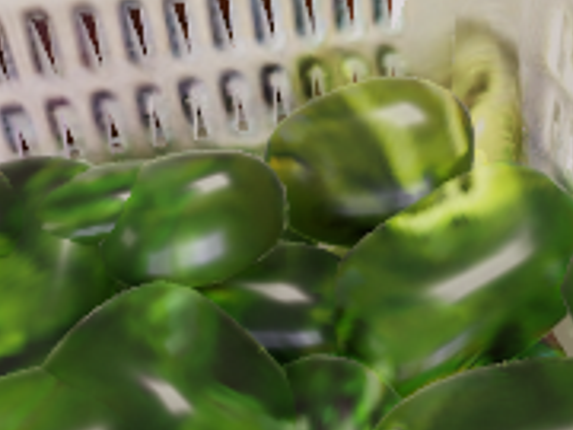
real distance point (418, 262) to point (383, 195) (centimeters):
5
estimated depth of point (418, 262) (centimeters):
32
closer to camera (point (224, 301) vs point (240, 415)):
point (240, 415)
